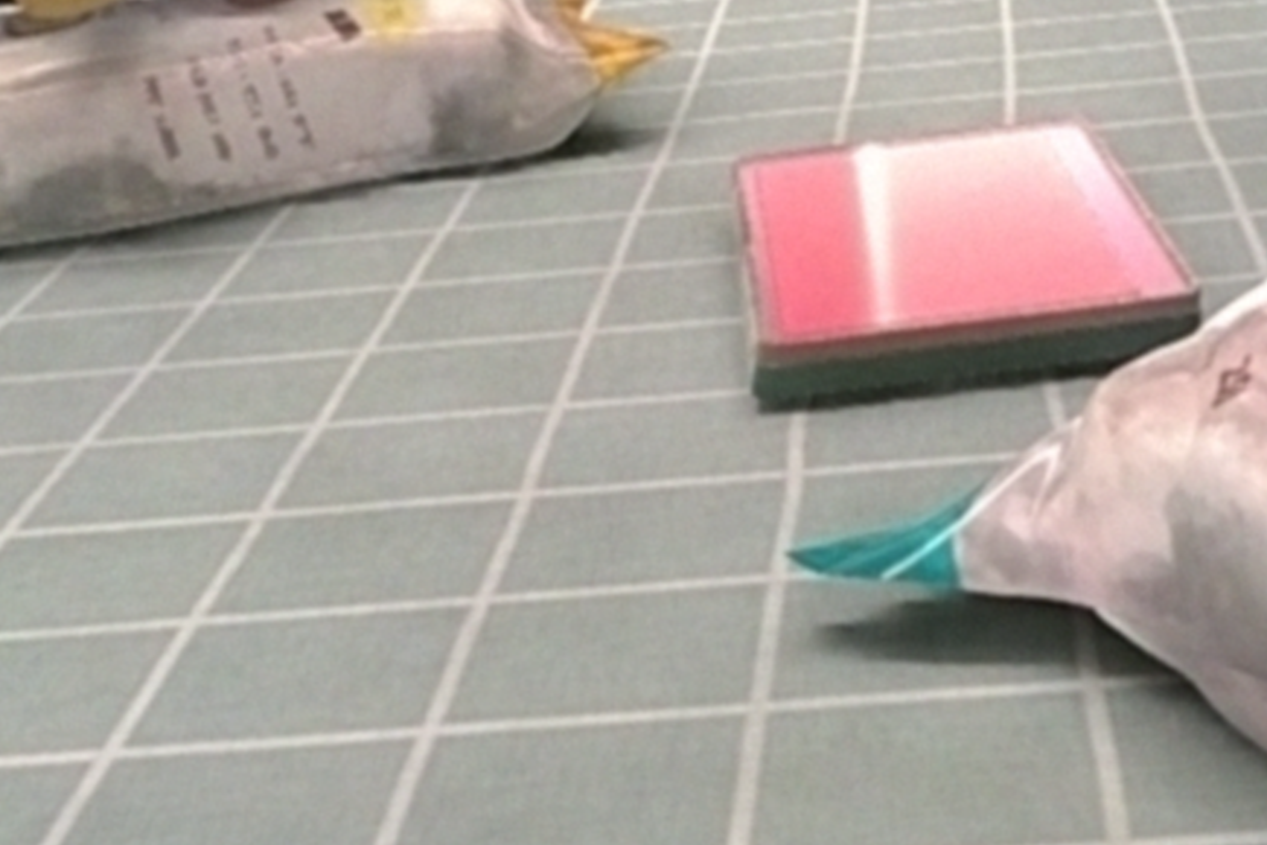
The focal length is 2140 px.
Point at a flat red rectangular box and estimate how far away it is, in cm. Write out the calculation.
Location: (936, 284)
Edges: (740, 280), (1161, 227)
Size in the image = √((1161 − 740)² + (280 − 227)²) = 424 px
True size ≈ 8.5 cm
Depth = focal length × true size ÷ size in the image = 2140 × 8.5 ÷ 424 = 42.9 cm
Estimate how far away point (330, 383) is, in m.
0.431
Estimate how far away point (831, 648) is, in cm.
31.4
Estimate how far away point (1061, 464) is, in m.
0.307
